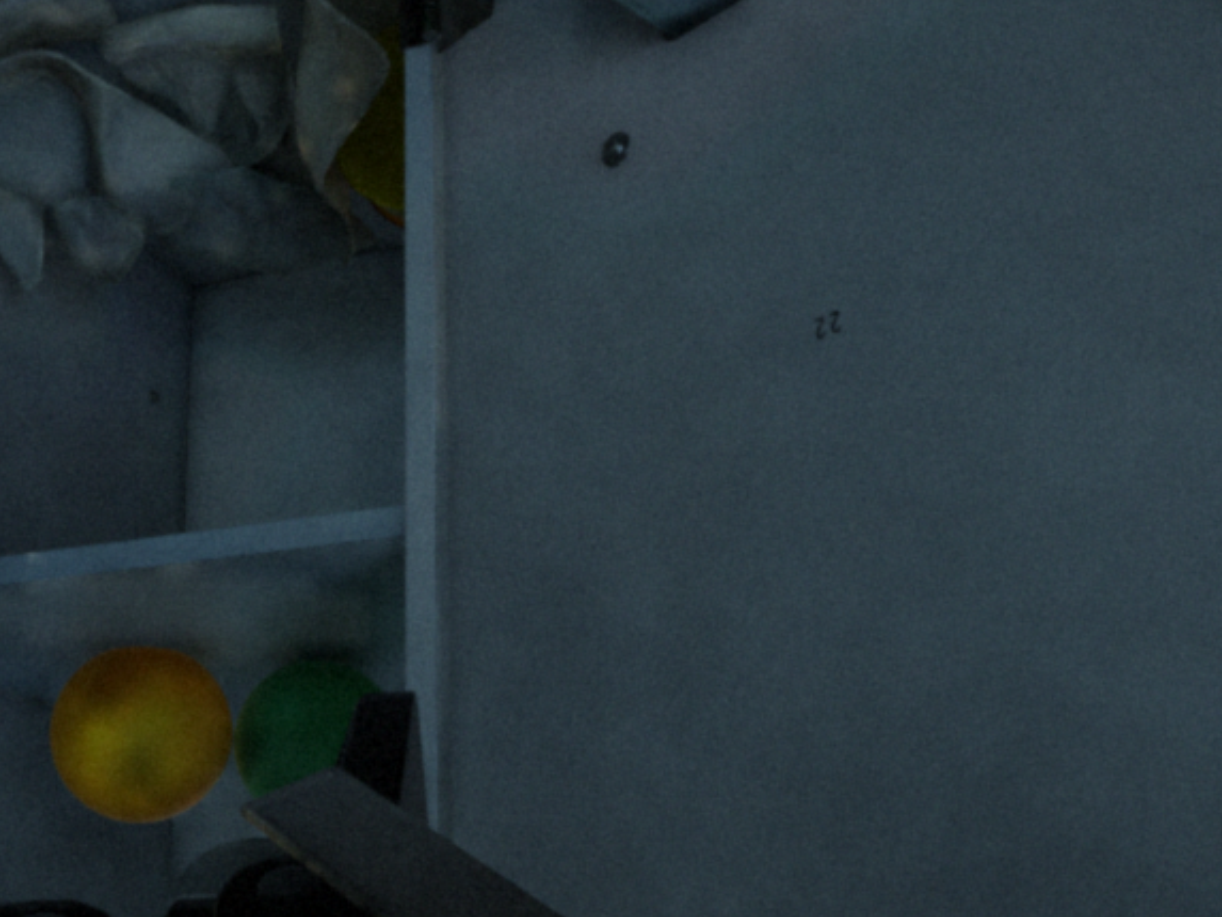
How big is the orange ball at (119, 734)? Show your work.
Real size ~ 6.4 cm
Opposite edges: (49, 734), (231, 734)
Size in pixels = 231 - 49 = 182 px
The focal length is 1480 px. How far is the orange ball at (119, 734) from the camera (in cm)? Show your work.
Distance from the camera = focal length * real size / size in pixels = 1480 * 6.4 / 182 = 52.0 cm
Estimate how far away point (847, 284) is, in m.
0.313
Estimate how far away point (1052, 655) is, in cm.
26.6
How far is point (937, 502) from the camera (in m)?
0.289
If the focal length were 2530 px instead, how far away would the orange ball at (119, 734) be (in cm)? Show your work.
Distance from the camera = focal length * real size / size in pixels = 2530 * 6.4 / 182 = 89.0 cm
